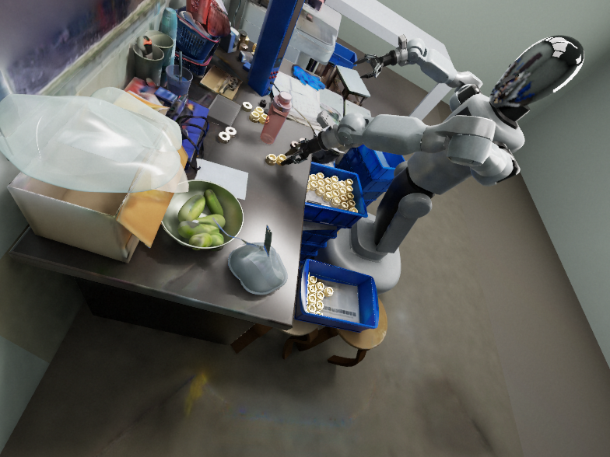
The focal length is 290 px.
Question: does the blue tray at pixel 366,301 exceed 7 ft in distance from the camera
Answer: No

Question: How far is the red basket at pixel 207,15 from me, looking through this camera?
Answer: 3.4 ft

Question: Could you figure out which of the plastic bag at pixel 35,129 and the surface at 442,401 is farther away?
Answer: The surface at 442,401

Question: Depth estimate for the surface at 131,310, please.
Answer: 3.7 ft

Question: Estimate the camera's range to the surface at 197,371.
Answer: 4.3 ft

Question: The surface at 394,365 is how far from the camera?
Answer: 5.7 ft

